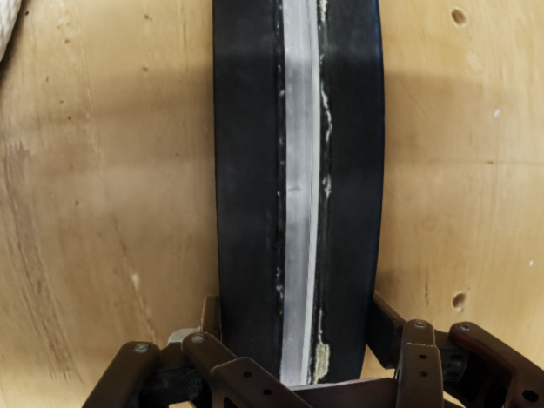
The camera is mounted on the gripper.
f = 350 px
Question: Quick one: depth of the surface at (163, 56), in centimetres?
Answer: About 14.0 cm

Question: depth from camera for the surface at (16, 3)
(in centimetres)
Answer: About 11.4 cm

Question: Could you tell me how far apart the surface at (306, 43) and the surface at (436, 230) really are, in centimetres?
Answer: About 11.3 cm

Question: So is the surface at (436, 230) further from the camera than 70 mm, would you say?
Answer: Yep

